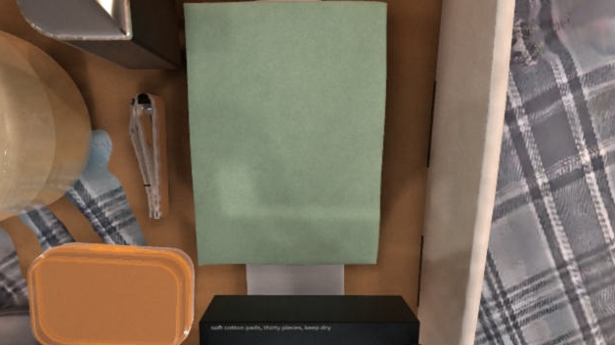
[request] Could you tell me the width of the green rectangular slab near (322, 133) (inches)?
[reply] 2.8
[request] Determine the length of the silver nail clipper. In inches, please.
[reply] 2.0
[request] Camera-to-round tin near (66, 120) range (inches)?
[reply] 5.0
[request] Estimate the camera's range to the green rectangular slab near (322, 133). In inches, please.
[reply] 4.9
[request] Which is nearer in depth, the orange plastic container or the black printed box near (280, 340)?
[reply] black printed box
